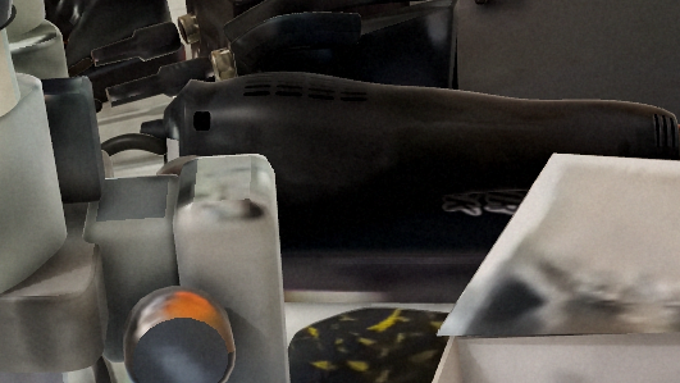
[request] how far is the spot at 621,185 from the spot at 315,89 in real life
Give it in mm. Just the number.
[reply] 200
[request] Of the spot at 265,205 and the spot at 441,127, which one is farther from the camera?
[reply] spot at 441,127
[request] What is the depth value of the black cord at 160,150, in mm? Just the number.
[reply] 568
[request] Is the distance from the camera to the spot at 123,8 greater than the distance to the spot at 621,185? True or false?
[reply] true
[request] Who's farther from the camera here, the spot at 123,235 or the spot at 288,220?
[reply] spot at 288,220
[request] Compute the depth of the spot at 315,89 in camera coordinates. Give it in mm. Just the number.
[reply] 556
